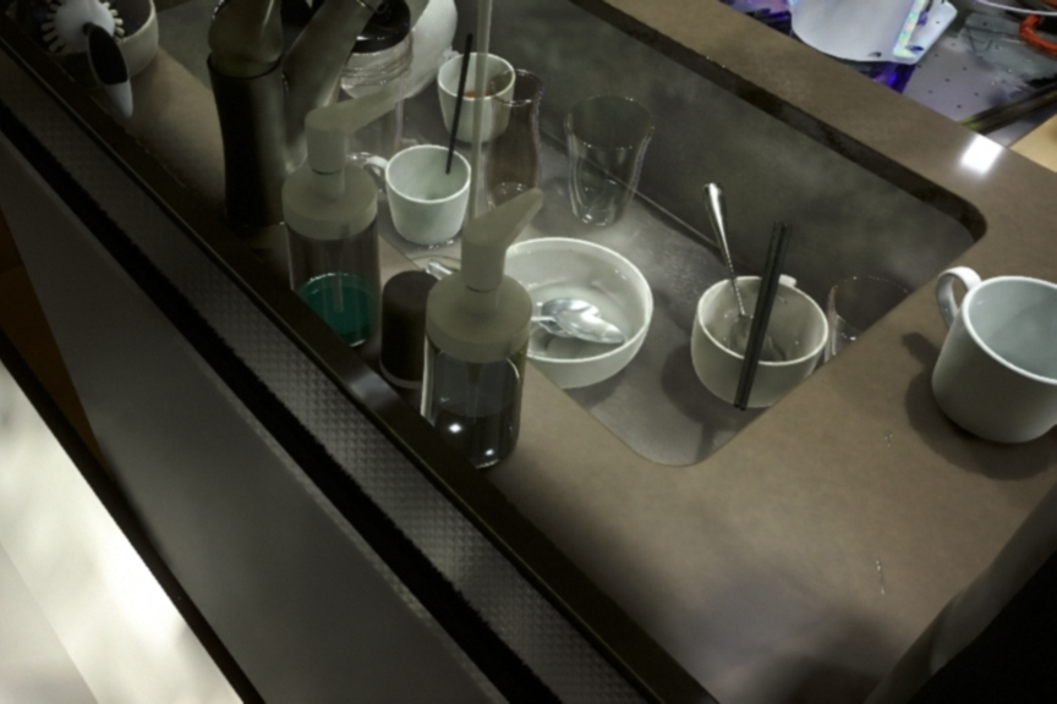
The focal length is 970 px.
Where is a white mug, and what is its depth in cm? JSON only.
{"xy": [1001, 381], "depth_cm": 57.4}
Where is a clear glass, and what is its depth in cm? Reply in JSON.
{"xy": [612, 132], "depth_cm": 101.3}
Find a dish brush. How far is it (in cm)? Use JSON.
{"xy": [96, 34], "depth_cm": 78.8}
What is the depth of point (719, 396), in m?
0.86
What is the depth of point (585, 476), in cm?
59.5
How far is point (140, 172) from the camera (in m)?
0.62
